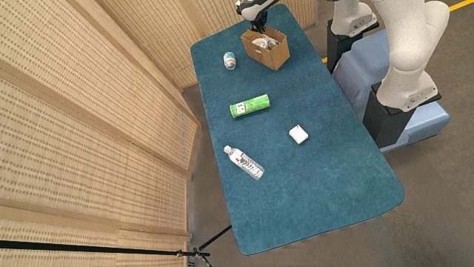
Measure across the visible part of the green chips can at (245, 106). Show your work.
True span ≈ 19.7 cm
Opposite edges: (232, 111), (268, 99)
Span in the image = √((268 - 232)² + (111 - 99)²) = 38 px
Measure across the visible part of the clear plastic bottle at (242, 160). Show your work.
True span ≈ 20.6 cm
Opposite edges: (227, 149), (262, 175)
Span in the image = √((262 - 227)² + (175 - 149)²) = 44 px
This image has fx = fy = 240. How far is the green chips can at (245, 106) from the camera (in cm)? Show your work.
Distance from the camera = focal length × true span / span in the image = 240 × 19.7 / 38 = 124.4 cm
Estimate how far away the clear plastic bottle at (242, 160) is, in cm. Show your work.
Distance from the camera = focal length × true span / span in the image = 240 × 20.6 / 44 = 112.4 cm
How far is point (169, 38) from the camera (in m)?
2.006
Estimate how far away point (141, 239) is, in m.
1.352
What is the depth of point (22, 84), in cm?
93.6
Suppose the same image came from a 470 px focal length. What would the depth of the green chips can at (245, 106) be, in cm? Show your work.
Distance from the camera = focal length × true span / span in the image = 470 × 19.7 / 38 = 243.7 cm
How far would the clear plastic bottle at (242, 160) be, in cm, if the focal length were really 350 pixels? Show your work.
Distance from the camera = focal length × true span / span in the image = 350 × 20.6 / 44 = 163.9 cm
